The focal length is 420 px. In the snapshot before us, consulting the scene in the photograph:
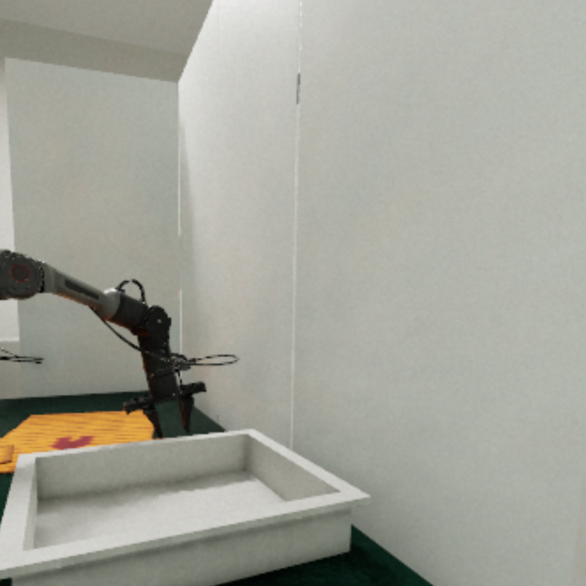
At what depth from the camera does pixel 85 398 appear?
119.6cm

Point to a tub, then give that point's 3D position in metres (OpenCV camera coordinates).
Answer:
(166,502), at (-0.181, 0.299, 0.515)

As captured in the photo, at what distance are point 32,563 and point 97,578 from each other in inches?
2.42

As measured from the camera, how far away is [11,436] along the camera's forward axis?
29.66 inches

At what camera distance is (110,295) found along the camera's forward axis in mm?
671

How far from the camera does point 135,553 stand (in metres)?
0.318

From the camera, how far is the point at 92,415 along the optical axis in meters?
0.962

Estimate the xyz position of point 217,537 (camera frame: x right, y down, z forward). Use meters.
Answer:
(-0.076, 0.242, 0.360)

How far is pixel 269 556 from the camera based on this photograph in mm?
388

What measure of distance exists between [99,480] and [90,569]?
260 millimetres

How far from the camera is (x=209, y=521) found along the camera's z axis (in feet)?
1.166

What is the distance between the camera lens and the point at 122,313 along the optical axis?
2.230 feet

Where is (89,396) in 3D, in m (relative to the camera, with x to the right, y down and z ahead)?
(-0.681, 0.356, 1.225)

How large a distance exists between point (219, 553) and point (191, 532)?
5.0cm
